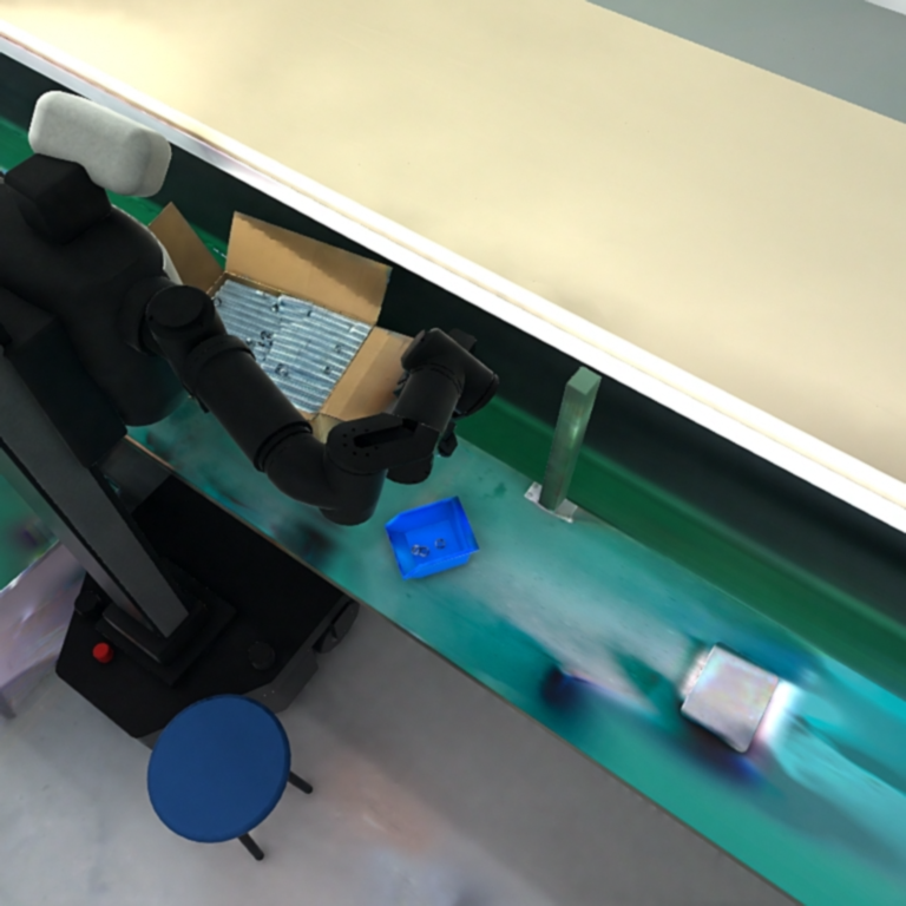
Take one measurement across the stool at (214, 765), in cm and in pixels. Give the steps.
Actual span ≈ 27.6 cm
Opposite edges: (165, 729), (273, 808)
Apparent span = √((273 - 165)² + (808 - 729)²) = 134 px
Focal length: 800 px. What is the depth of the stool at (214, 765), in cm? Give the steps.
Distance from the camera = focal length × actual span / apparent span = 800 × 27.6 / 134 = 164.8 cm
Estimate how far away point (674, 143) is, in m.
1.453
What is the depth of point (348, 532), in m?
1.510
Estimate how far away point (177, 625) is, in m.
1.762
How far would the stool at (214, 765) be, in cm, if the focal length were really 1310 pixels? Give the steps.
Distance from the camera = focal length × actual span / apparent span = 1310 × 27.6 / 134 = 269.8 cm
